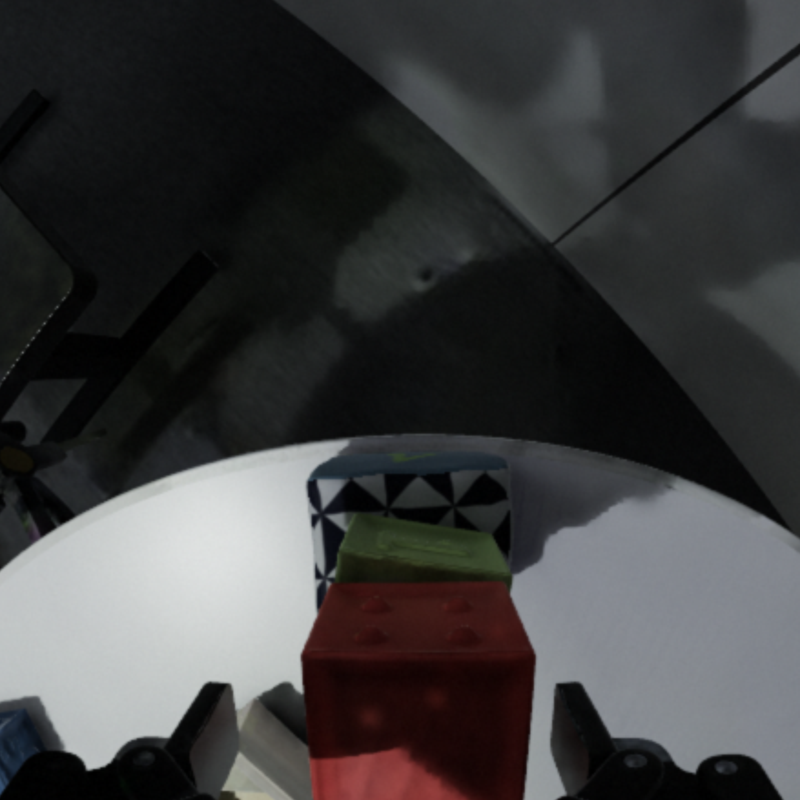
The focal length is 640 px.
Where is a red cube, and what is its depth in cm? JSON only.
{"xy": [427, 748], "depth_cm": 14.6}
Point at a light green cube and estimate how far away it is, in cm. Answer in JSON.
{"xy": [361, 556], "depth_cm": 19.1}
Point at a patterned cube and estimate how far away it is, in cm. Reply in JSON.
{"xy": [403, 491], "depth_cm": 24.1}
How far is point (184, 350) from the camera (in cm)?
135.0
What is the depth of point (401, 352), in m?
1.356
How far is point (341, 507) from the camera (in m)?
0.241
